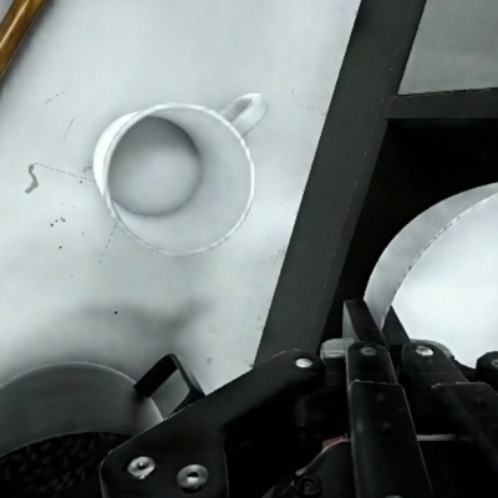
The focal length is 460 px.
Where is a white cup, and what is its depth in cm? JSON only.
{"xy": [162, 161], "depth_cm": 27.5}
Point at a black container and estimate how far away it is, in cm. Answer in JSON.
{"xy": [10, 407], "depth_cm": 22.6}
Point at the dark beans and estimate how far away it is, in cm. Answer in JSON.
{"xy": [79, 471], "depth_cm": 29.3}
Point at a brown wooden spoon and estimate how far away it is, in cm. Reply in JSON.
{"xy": [4, 50], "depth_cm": 22.1}
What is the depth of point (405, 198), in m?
0.272
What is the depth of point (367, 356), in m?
0.119
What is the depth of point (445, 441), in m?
0.093
